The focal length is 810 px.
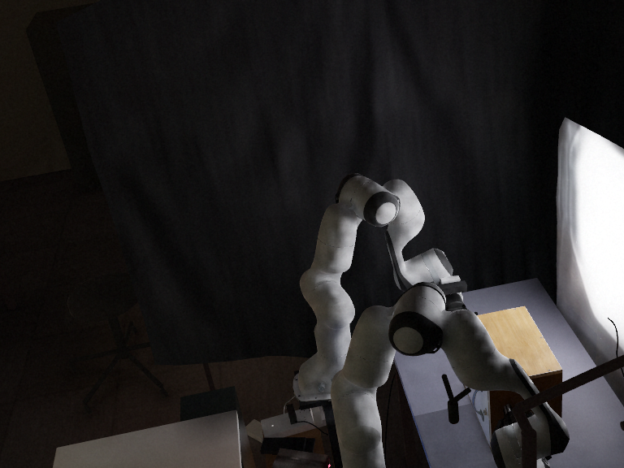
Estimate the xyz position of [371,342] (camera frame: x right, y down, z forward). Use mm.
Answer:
(137, 249, 1846)

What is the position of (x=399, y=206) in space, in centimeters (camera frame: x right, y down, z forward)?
(25.3, -7.9, 232.4)

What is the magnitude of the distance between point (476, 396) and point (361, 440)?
57.2 cm

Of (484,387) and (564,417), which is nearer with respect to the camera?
(484,387)

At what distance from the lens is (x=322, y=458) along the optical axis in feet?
8.663

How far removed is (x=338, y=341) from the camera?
245.4cm

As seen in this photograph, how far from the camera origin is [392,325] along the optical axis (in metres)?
1.759

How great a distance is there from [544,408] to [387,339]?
1.290ft

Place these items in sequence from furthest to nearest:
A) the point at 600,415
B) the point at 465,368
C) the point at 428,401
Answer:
the point at 428,401
the point at 600,415
the point at 465,368

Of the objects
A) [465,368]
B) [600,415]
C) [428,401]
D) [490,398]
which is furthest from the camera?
[428,401]

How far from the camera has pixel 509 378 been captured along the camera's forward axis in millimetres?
1797

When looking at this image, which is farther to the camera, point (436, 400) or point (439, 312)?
point (436, 400)

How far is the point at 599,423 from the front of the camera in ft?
7.514

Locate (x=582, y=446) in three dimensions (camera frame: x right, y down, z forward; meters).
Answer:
(0.758, 0.596, 2.229)

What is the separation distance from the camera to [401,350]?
69.51 inches

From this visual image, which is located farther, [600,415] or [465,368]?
[600,415]

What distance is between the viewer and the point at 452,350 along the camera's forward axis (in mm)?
1786

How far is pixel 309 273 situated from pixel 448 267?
47.4 cm

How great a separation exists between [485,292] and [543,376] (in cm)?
78.9

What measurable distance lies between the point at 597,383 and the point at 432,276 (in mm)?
599

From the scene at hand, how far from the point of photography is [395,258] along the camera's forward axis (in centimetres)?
250.6

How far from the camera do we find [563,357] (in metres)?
2.552

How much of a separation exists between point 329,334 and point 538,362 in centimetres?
62.1
